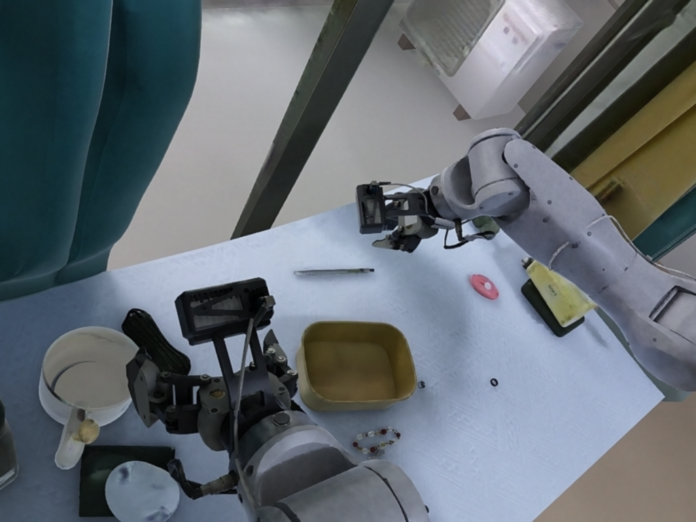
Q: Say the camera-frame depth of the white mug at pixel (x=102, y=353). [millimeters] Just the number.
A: 739
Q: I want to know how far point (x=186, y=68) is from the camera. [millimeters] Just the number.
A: 460
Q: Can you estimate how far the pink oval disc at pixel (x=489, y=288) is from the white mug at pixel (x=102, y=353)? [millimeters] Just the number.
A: 654
